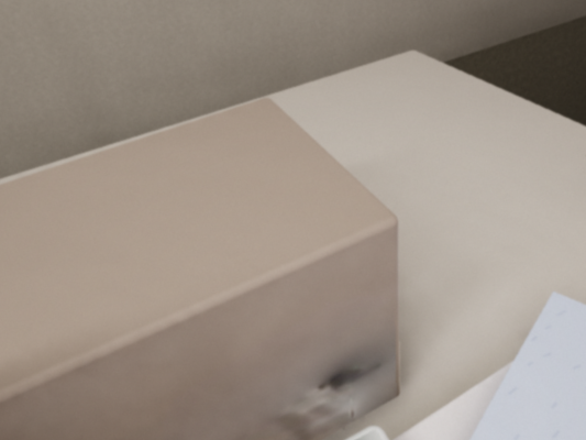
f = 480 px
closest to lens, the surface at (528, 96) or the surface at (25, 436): the surface at (25, 436)
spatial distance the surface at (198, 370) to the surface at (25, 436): 3.8 cm
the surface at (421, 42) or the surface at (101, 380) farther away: the surface at (421, 42)
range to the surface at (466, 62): 44.0 cm
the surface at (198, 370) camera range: 11.8 cm
